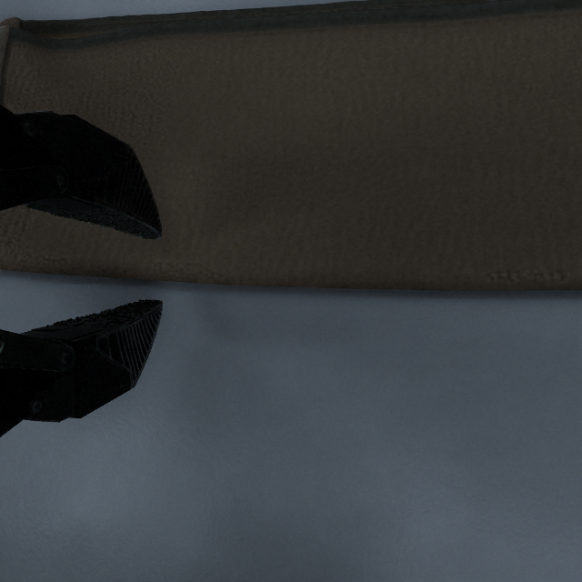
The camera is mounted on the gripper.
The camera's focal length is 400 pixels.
[INFO] greater camera distance (the spot at pixel (259, 145), the spot at pixel (336, 575)): the spot at pixel (259, 145)
[INFO] range to the spot at pixel (126, 380): 150mm
[INFO] range to the spot at pixel (405, 232): 206mm
[INFO] depth order the spot at pixel (202, 383) vs the spot at pixel (1, 80) - farther: the spot at pixel (1, 80)
[INFO] the spot at pixel (157, 495) camera depth: 206mm
[INFO] spatial distance the spot at pixel (202, 383) to the spot at pixel (259, 145): 135mm
